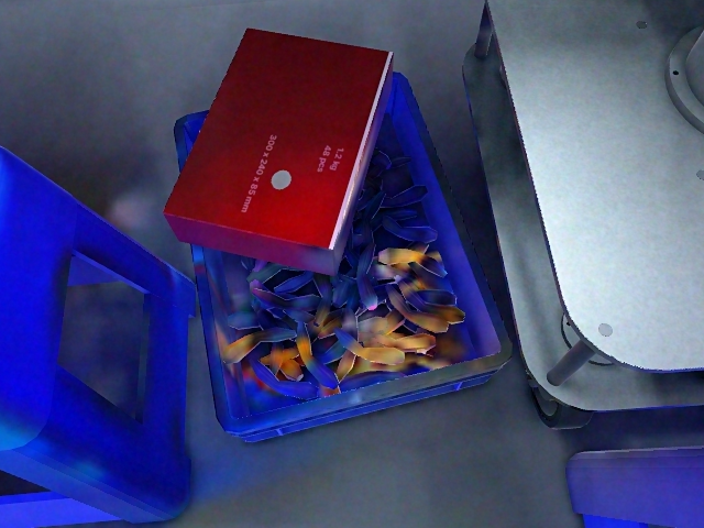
**Is the camera more than 150 centimeters away from the red box at (271, 100)?**
Nope.

**i need the depth for the spot at (418, 0)
Report lengths in centimeters. Round it.**
134 centimeters.

**Give an estimate of the distance between the red box at (271, 100) and the spot at (403, 146). Report lengths in centimeters. Round it.**
28 centimeters.

**Find the real distance, not the image one, between the spot at (73, 305) and the spot at (361, 133). Report lengths in centimeters. Round it.**
58 centimeters.

